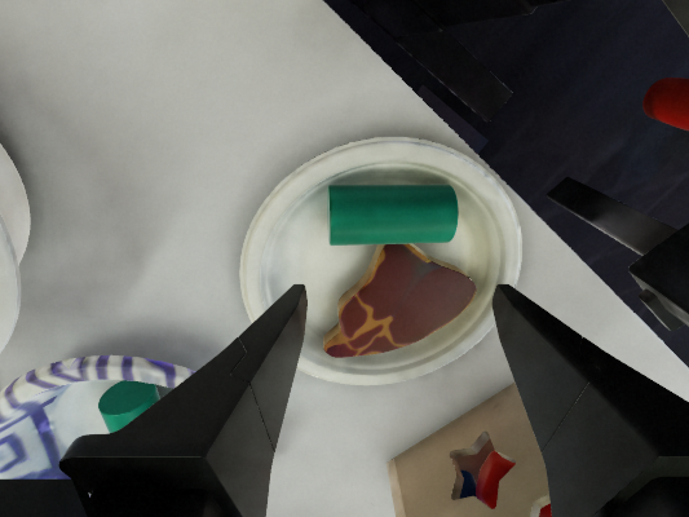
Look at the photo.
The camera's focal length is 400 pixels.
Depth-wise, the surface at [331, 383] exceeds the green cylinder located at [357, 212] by 9 cm.
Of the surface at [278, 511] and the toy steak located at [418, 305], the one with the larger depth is the surface at [278, 511].
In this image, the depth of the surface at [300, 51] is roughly 18 cm.
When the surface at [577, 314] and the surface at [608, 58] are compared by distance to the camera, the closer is the surface at [577, 314].
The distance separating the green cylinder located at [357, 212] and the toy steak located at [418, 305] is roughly 7 cm.
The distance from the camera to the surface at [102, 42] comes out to 17 cm.
